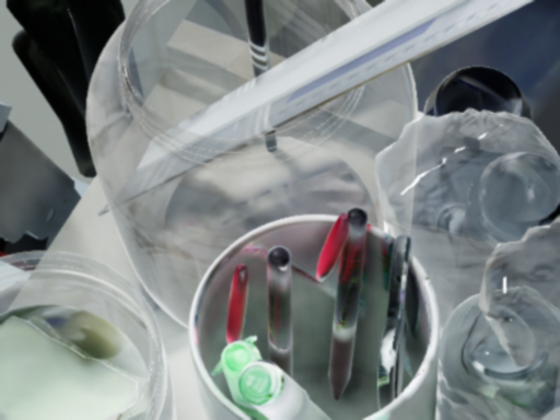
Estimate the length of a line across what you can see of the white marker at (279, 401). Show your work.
Actual span ≈ 1.4 cm
Edges: (266, 417), (297, 382)
Apparent span = sqrt((297 - 266)^2 + (417 - 382)^2) = 47 px
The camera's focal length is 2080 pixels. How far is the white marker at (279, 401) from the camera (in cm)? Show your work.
Distance from the camera = focal length * actual span / apparent span = 2080 * 1.4 / 47 = 62.0 cm
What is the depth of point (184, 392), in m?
0.762
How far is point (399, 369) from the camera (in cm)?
68.2
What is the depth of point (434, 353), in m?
0.642
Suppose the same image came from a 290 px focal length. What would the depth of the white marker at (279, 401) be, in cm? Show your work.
Distance from the camera = focal length * actual span / apparent span = 290 * 1.4 / 47 = 8.6 cm
